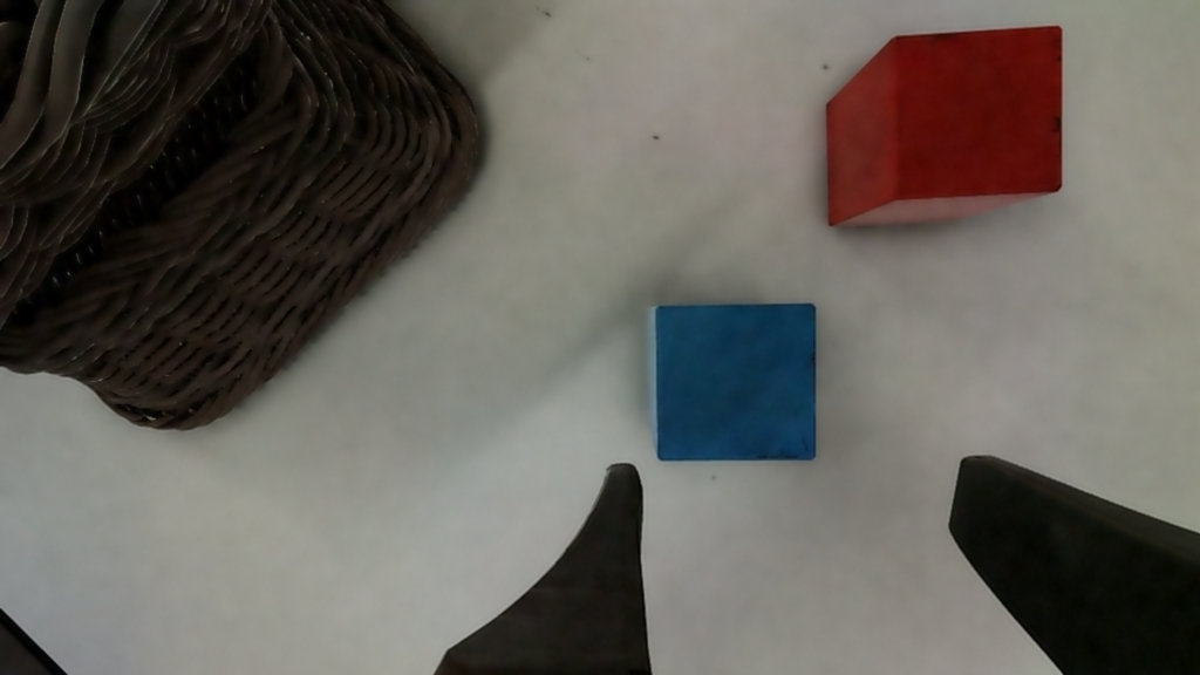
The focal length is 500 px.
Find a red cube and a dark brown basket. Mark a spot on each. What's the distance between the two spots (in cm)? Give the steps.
Red cube: at (900, 158), depth ≈ 15.1 cm
Dark brown basket: at (174, 246), depth ≈ 14.5 cm
Difference across the image ≈ 21.7 cm
Depth difference = 15.1 − 14.5 = 0.6 cm
Straight-line distance = √(difference across the image² + depth difference²) = √(21.7² + 0.6²) = 21.7 cm
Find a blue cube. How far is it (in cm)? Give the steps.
Position in the image: (725, 390)
Edge pixels: (647, 383), (815, 381)
Size in pixels = √((815 − 647)² + (383 − 381)²) = 168 px
Physical size ≈ 5.5 cm
Depth = focal length × physical size ÷ size in pixels = 500 × 5.5 ÷ 168 = 16.4 cm
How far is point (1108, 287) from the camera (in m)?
0.198
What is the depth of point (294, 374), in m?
0.212
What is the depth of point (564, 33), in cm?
20.1
